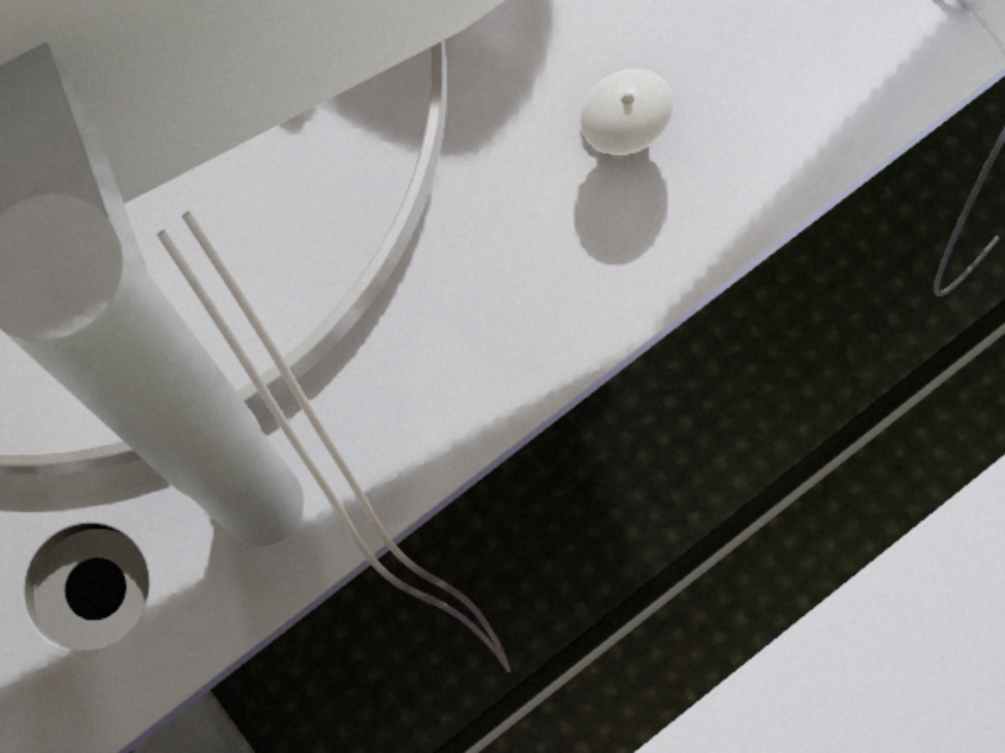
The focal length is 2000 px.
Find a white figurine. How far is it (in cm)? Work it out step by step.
Pixel: (638, 122)
Edge pixels: (590, 147), (660, 77)
Size in the image = √((660 − 590)² + (147 − 77)²) = 99 px
Actual size ≈ 5.1 cm
Depth = focal length × actual size / size in the image = 2000 × 5.1 / 99 = 103.0 cm
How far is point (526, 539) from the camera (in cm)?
194.2
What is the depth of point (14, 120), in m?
0.67
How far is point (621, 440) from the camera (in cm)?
196.0
